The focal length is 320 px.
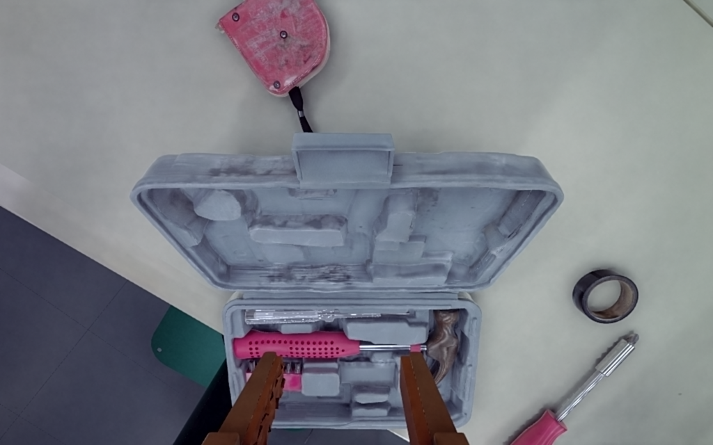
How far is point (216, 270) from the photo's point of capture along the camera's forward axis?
22.3 centimetres

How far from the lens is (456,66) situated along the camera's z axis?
223mm

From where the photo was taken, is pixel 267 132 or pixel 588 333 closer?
pixel 267 132

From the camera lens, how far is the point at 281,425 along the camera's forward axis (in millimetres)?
267

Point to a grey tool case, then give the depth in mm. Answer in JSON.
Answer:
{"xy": [448, 208], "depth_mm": 182}

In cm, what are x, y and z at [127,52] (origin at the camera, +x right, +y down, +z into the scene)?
(-15.8, -11.7, 22.2)

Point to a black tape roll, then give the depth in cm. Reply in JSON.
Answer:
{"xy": [581, 286], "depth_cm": 25.5}

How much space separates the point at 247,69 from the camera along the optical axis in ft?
0.736

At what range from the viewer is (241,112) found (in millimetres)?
231

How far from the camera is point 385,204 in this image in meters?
0.166

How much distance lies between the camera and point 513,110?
0.229 m

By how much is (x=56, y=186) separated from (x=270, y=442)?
132.4 centimetres

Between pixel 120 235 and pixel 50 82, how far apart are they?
11.6 centimetres

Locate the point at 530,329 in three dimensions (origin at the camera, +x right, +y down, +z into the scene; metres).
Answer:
(0.146, 0.090, 0.272)

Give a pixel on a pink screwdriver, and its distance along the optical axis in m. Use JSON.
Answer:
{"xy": [550, 423], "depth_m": 0.278}

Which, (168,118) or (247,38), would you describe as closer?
(247,38)

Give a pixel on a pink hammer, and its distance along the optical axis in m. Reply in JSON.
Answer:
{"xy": [441, 342], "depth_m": 0.250}

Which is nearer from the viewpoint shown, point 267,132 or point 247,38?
point 247,38

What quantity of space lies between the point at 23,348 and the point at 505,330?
63.30 inches

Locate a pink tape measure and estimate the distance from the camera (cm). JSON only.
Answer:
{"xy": [296, 57], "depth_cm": 20.4}

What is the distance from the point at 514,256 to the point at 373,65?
0.155 metres

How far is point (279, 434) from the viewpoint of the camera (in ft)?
4.029
